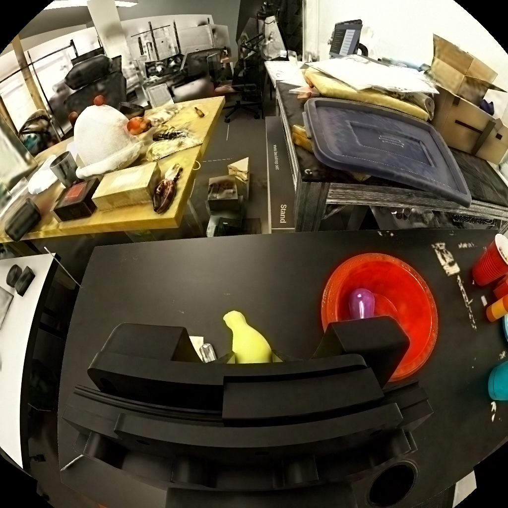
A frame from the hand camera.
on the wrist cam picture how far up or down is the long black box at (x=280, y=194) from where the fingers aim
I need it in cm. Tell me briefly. Roughly 4.0 cm up.
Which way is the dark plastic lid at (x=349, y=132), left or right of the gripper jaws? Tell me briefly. Right, I think.
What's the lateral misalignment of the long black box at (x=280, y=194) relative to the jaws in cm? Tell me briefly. 7.9 cm right, roughly.
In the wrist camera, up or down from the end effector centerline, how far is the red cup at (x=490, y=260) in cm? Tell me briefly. Move 1.8 cm up.
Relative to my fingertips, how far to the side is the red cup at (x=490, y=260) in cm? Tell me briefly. It comes to 43.9 cm right.
